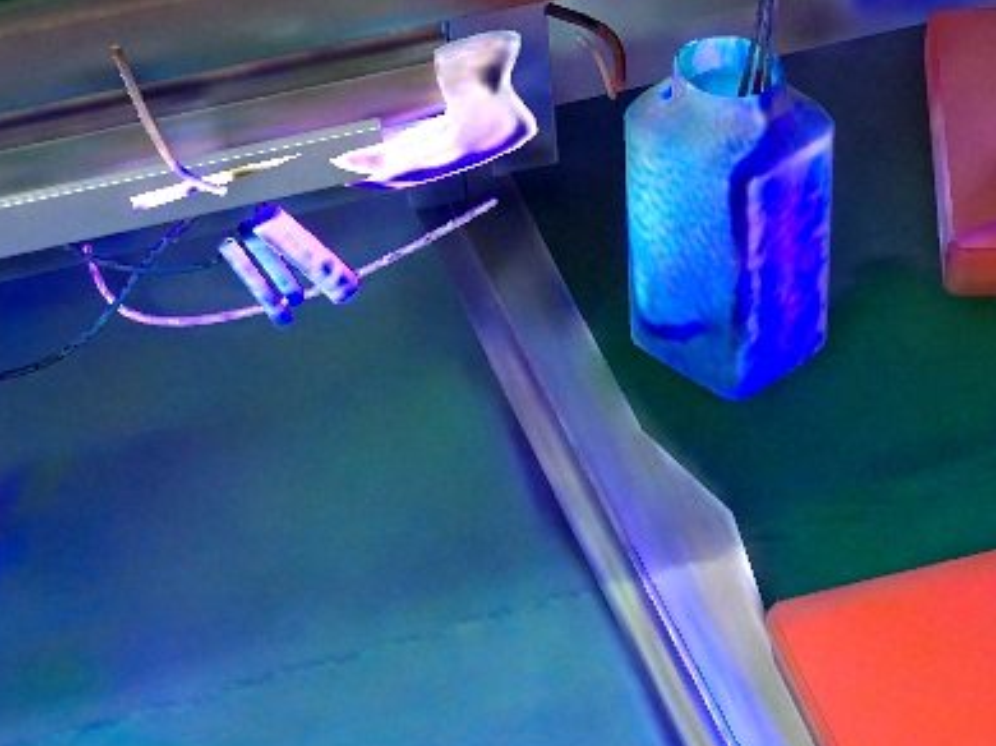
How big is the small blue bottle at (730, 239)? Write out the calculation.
True span ≈ 13.5 cm
Opposite edges: (730, 36), (730, 398)
Span in the image = 398 - 36 = 362 px
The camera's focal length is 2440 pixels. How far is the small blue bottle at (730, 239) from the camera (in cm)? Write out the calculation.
Distance = focal length × true span / span in the image = 2440 × 13.5 / 362 = 91.0 cm
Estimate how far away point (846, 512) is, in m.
0.873
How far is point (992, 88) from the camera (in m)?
1.029
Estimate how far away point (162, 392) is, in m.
0.924
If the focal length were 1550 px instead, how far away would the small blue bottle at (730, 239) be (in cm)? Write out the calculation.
Distance = focal length × true span / span in the image = 1550 × 13.5 / 362 = 57.8 cm
